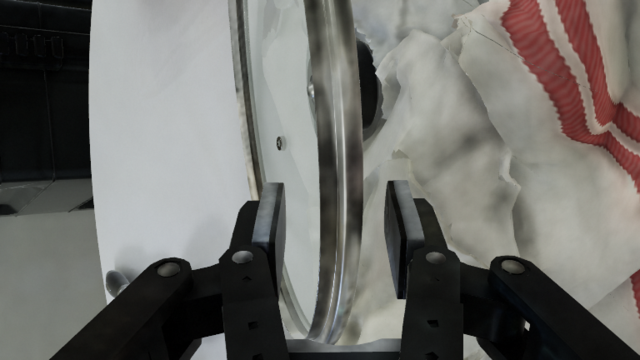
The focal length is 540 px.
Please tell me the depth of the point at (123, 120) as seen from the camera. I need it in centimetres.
64.3 cm

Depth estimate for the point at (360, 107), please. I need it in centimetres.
14.8 cm

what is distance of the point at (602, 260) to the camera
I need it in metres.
0.174 m

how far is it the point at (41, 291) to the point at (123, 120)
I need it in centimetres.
109.6 cm

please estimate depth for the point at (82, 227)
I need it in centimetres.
160.3 cm

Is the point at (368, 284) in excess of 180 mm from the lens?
yes

